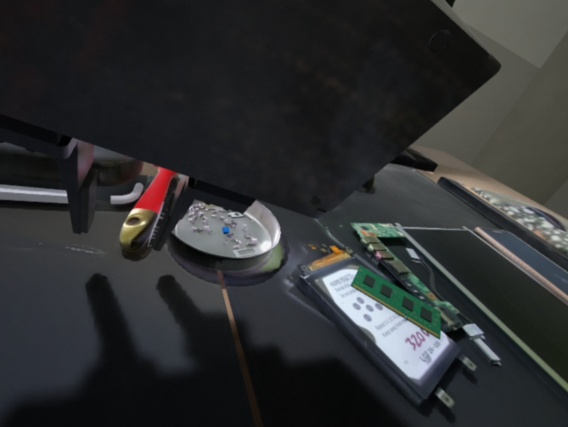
measured depth of the metal screw tray near (182, 238) (cm) = 20.9
more distant: the surface at (10, 121) or the green ram module near (367, 279) = green ram module near (367, 279)
spatial distance the metal screw tray near (182, 238) to the laptop screen panel near (546, 342) (cm) = 30.8
the surface at (266, 281) distance from viewpoint (cm) = 20.4
distance from camera to the laptop screen panel near (546, 342) (cm) = 23.9
distance camera to the hard drive near (366, 324) (cm) = 18.6
